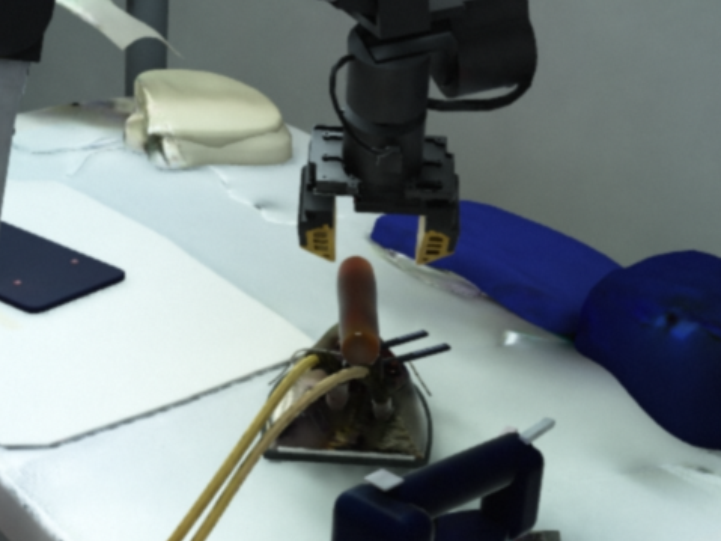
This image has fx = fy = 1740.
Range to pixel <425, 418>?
1.36 m
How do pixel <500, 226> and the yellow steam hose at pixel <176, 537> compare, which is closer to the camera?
The yellow steam hose at pixel <176, 537>
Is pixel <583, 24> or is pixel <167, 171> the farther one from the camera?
Pixel <583, 24>
